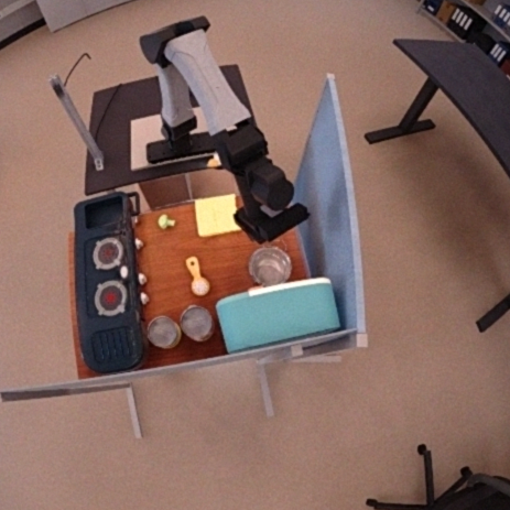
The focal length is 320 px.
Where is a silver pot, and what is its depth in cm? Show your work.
Location: (270, 259)
Edges: (251, 275), (288, 256)
Size in pixels = sqrt((288 - 251)^2 + (275 - 256)^2) = 42 px
Actual size: about 9.9 cm
Depth = focal length * actual size / size in pixels = 320 * 9.9 / 42 = 75.4 cm
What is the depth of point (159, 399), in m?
1.365
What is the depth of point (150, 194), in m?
1.098
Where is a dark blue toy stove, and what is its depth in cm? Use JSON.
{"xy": [107, 308], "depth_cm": 67.6}
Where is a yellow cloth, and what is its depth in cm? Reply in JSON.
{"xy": [212, 213], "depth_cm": 77.3}
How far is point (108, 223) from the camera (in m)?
0.752
